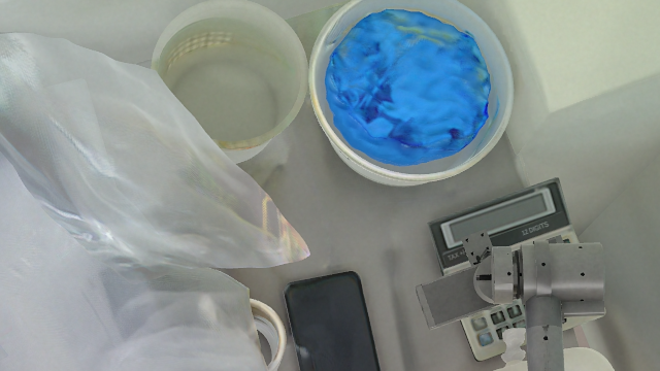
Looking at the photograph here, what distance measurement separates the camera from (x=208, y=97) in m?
2.055

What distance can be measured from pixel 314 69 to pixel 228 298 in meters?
0.248

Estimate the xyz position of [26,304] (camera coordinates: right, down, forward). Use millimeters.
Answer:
(-288, 113, 1835)

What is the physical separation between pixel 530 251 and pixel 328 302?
0.358 m

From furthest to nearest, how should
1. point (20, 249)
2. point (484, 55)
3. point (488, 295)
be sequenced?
point (484, 55), point (20, 249), point (488, 295)

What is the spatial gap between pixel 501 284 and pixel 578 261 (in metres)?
0.070

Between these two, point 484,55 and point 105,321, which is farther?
point 484,55

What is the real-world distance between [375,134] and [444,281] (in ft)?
0.610

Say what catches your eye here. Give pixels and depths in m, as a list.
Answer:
- black phone [314,309]: 2.000 m
- crumpled blue material [389,112]: 1.956 m

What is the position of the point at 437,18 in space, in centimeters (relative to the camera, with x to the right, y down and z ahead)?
(11.2, -17.4, 201.3)

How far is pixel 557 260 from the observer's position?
1.692 metres

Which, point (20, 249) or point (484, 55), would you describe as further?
point (484, 55)

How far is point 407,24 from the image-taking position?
2.006 meters

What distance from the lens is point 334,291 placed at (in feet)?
6.586

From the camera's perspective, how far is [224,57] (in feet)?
6.771

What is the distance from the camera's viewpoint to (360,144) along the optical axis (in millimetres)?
1957

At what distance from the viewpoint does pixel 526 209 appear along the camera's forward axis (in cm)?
204.1

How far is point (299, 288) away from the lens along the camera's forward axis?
200.4 centimetres
